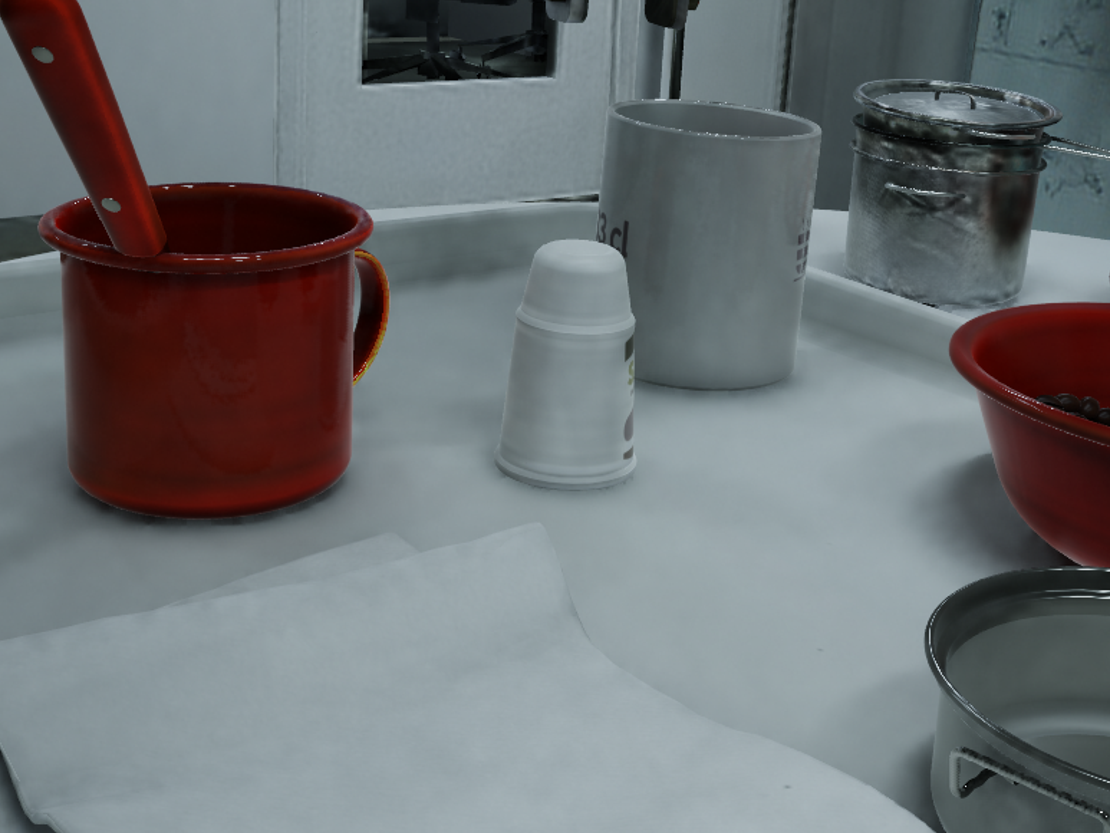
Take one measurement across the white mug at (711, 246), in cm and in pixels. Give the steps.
Actual size ≈ 8.0 cm
Edges: (596, 236), (806, 255)
Size in pixels = √((806 - 596)² + (255 - 236)²) = 211 px
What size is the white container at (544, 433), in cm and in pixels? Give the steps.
Actual size ≈ 7.7 cm
Edges: (565, 240), (565, 490)
Size in pixels = 490 - 240 = 250 px
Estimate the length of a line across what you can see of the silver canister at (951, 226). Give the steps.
Actual size ≈ 8.7 cm
Edges: (848, 216), (1030, 235)
Size in pixels = √((1030 - 848)² + (235 - 216)²) = 183 px
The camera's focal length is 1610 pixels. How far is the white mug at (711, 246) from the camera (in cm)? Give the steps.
Distance from the camera = focal length × actual size / size in pixels = 1610 × 8.0 / 211 = 61.0 cm
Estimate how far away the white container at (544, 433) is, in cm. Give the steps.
Distance from the camera = focal length × actual size / size in pixels = 1610 × 7.7 / 250 = 49.6 cm
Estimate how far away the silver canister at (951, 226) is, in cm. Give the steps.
Distance from the camera = focal length × actual size / size in pixels = 1610 × 8.7 / 183 = 76.5 cm
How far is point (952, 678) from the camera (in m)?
0.355
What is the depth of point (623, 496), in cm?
49.5
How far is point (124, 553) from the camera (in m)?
0.429
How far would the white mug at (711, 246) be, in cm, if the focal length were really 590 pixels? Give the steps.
Distance from the camera = focal length × actual size / size in pixels = 590 × 8.0 / 211 = 22.4 cm
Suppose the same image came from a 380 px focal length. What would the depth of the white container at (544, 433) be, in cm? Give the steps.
Distance from the camera = focal length × actual size / size in pixels = 380 × 7.7 / 250 = 11.7 cm
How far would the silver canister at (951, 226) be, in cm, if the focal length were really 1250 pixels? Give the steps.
Distance from the camera = focal length × actual size / size in pixels = 1250 × 8.7 / 183 = 59.4 cm
